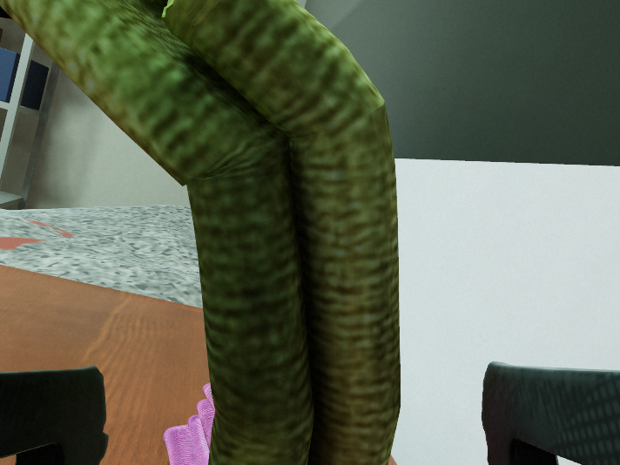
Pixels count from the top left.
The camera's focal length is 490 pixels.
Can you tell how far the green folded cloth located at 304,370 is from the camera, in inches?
2.5 in
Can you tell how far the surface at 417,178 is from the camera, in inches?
26.7 in
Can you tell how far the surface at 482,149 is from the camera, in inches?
21.5 in
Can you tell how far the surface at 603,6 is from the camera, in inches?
16.5 in
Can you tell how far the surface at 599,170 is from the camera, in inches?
14.5 in
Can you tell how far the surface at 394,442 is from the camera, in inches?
21.7 in
